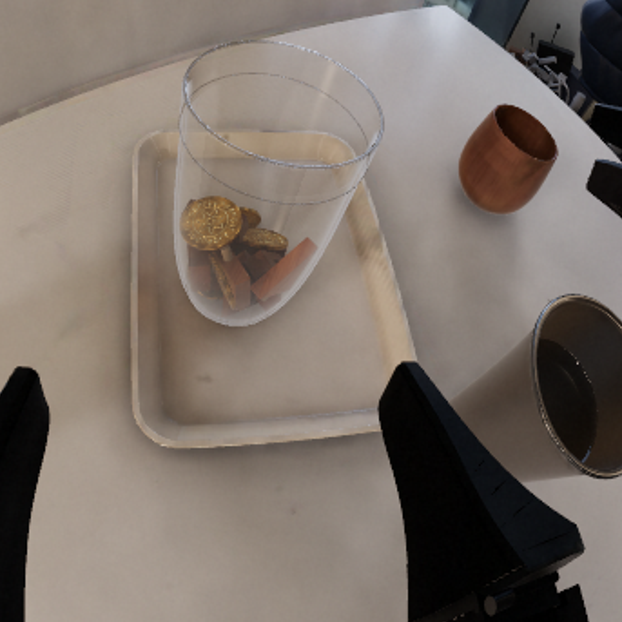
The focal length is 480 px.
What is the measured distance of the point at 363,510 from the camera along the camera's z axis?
10.78 inches

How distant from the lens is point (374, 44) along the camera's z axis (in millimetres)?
502

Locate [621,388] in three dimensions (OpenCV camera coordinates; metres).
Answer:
(0.173, 0.044, 0.228)

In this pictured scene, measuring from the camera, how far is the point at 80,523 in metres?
0.226

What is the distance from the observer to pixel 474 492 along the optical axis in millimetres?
100

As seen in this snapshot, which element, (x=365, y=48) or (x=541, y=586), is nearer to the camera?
(x=541, y=586)

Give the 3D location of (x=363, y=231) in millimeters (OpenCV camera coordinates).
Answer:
(40, -57, 351)

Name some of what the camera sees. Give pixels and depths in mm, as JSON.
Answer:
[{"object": "brown wooden cup", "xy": [524, 145], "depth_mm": 397}, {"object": "silver metal cup", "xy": [568, 376], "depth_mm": 247}, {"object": "clear cup", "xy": [249, 144], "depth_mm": 257}]

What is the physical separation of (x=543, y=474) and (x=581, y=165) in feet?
1.424

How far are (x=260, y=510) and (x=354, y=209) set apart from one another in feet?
0.731

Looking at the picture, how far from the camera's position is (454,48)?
55.0cm

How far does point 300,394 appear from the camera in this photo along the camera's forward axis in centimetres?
29.2

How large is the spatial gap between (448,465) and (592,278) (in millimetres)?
399

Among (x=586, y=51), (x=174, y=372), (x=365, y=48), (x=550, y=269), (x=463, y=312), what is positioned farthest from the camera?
(x=586, y=51)

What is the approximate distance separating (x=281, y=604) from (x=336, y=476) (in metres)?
0.082

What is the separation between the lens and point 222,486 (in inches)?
10.16

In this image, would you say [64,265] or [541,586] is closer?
[541,586]

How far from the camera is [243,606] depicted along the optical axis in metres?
0.232
